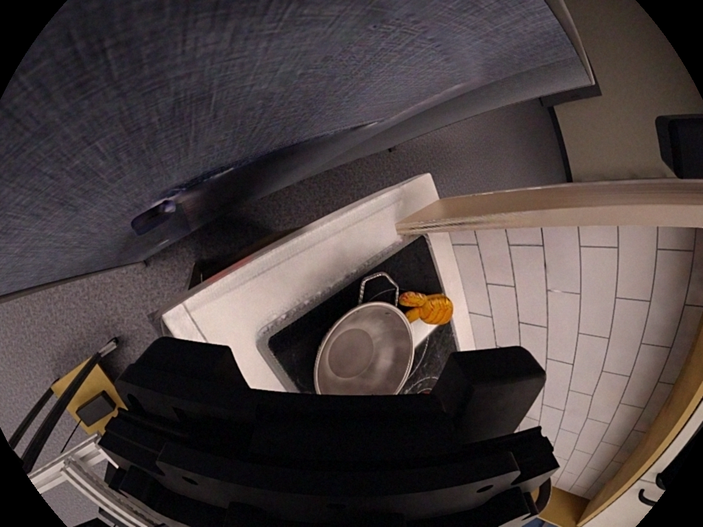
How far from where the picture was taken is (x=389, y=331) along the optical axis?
231 mm

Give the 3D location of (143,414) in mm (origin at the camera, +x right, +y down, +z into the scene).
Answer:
(-43, 31, 37)

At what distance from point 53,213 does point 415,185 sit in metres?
0.289

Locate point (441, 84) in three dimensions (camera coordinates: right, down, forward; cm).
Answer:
(8.8, -17.5, 21.0)

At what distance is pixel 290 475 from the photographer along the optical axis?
2.4 cm

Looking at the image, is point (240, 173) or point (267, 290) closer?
point (267, 290)

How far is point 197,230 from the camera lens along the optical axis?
0.690 m

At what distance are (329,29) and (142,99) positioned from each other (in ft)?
0.232

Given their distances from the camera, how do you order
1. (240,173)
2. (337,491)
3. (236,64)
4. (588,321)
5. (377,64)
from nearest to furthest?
(337,491) < (236,64) < (377,64) < (588,321) < (240,173)

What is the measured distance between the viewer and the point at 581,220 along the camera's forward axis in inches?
4.30

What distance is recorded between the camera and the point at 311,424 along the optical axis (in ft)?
0.108

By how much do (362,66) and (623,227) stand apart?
0.222 metres

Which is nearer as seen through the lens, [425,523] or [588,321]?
[425,523]

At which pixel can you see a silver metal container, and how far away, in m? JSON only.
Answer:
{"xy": [368, 366], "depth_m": 0.231}

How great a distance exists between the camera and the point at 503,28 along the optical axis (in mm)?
93

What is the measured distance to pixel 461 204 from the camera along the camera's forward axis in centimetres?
22.0

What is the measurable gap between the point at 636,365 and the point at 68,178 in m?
0.435

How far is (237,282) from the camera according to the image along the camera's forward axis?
0.174 metres
